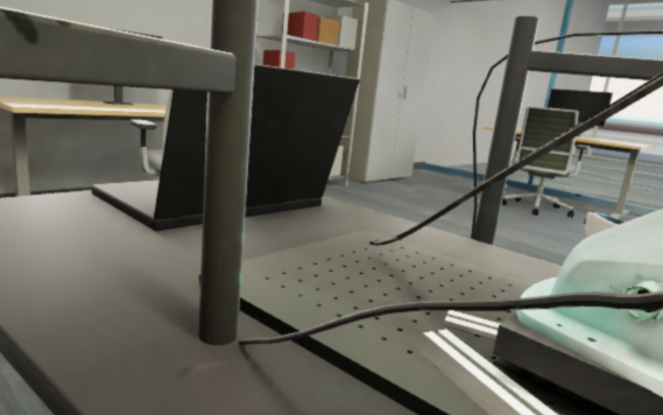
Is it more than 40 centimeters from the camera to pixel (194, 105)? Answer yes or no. yes
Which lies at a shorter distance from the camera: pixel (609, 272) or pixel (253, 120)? pixel (609, 272)
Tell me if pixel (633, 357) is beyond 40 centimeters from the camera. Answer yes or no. no
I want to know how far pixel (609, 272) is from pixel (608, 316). 3.1 centimeters
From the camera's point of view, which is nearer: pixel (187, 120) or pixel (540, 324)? pixel (540, 324)
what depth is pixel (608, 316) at 32.3 centimeters
